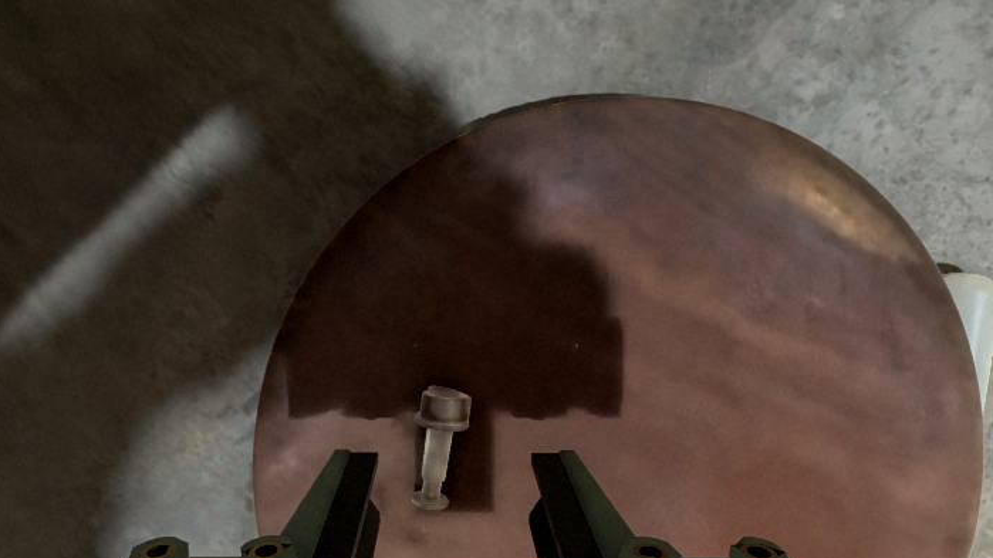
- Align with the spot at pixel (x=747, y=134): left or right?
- right
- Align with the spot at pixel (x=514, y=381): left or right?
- right
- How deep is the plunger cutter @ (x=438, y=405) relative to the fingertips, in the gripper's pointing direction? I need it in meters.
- ~0.045 m
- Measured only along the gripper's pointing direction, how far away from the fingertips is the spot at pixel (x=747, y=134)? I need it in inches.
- ~3.2 in
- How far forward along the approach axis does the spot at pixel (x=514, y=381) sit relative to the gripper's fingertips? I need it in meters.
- ~0.064 m
